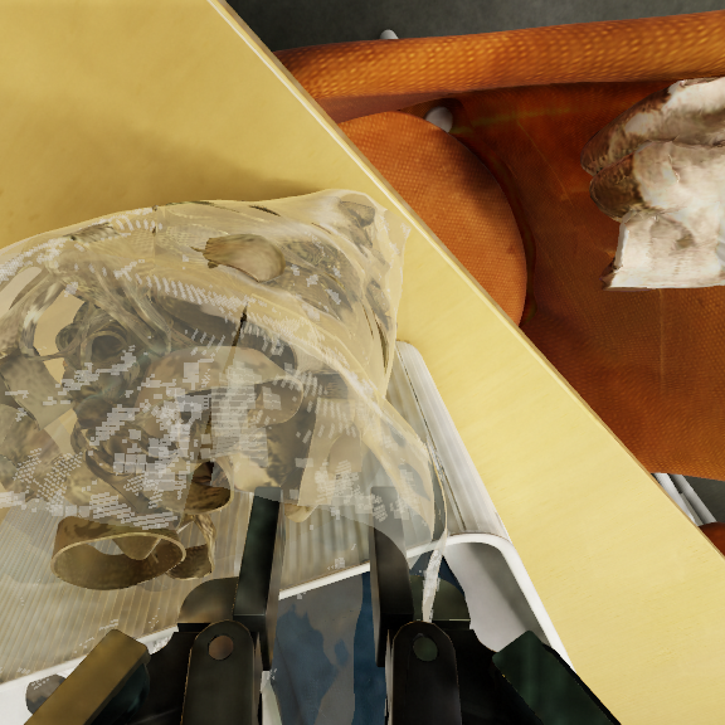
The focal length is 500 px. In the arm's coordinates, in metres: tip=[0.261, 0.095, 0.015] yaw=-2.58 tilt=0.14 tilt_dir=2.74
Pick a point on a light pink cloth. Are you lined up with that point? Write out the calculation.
Light pink cloth: pixel (706, 190)
Where the gripper would land: (319, 439)
Error right in the picture: about 0.240 m
Error up in the picture: about 0.015 m
Picture right, in the arm's axes = (cos(yaw), sin(yaw)) = (cos(-2.58), sin(-2.58)) = (-0.846, -0.533)
Picture up, in the arm's axes = (-sin(yaw), cos(yaw)) = (0.533, -0.846)
Move = error right * picture right + error up * picture up = 0.240 * (-0.846, -0.533) + 0.015 * (0.533, -0.846) = (-0.195, -0.141) m
Goal = tip + move = (0.261, 0.095) + (-0.195, -0.141) = (0.066, -0.046) m
Length of the move = sqrt((-0.195)^2 + (-0.141)^2) = 0.241 m
Lined up (within 0.02 m)? 0.241 >= 0.02, so no
